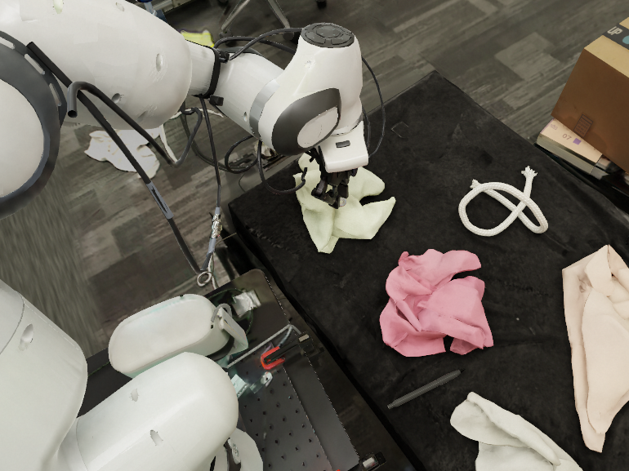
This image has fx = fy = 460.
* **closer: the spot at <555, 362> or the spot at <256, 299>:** the spot at <555, 362>
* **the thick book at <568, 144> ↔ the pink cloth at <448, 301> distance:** 87.3 cm
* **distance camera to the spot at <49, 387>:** 33.8 cm
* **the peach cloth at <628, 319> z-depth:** 75.6 cm
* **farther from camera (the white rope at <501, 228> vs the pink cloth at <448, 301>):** the white rope
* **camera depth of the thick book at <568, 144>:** 135.5 cm
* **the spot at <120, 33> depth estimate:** 34.7 cm
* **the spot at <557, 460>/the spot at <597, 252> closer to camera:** the spot at <557, 460>
